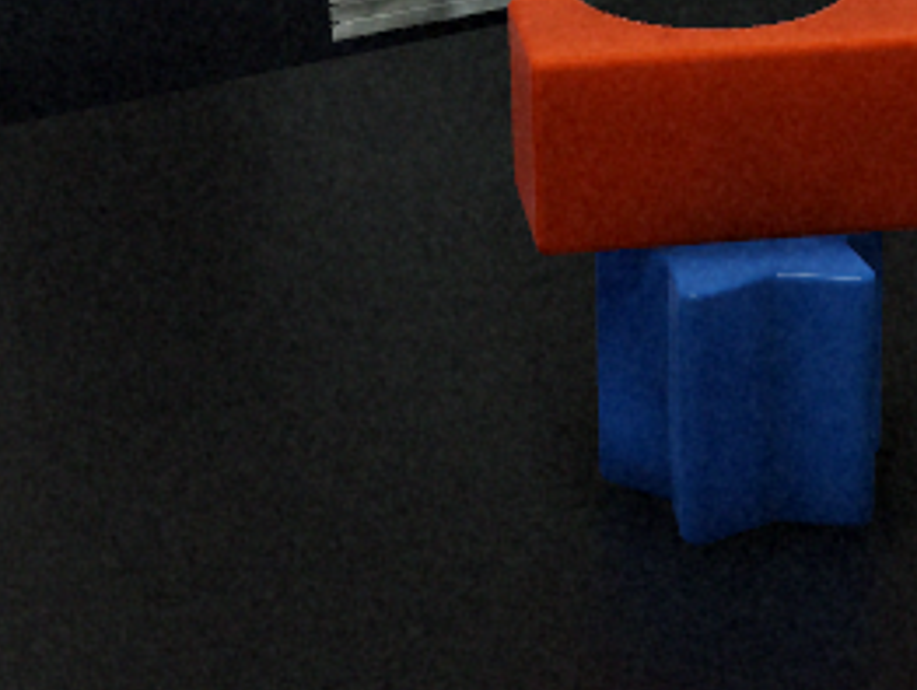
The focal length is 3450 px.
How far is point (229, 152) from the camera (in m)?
0.633
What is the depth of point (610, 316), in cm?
50.2
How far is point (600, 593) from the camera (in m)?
0.485
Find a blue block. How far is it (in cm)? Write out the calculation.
Location: (715, 387)
Edge pixels: (737, 242), (744, 532)
Apparent size = sqrt((744 - 737)^2 + (532 - 242)^2) = 290 px
Real size ≈ 4.2 cm
Depth = focal length * real size / apparent size = 3450 * 4.2 / 290 = 50.0 cm
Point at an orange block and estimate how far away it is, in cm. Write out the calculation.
Location: (813, 148)
Edge pixels: (728, 28), (739, 241)
Apparent size = sqrt((739 - 728)^2 + (241 - 28)^2) = 213 px
Real size ≈ 3.0 cm
Depth = focal length * real size / apparent size = 3450 * 3.0 / 213 = 48.6 cm
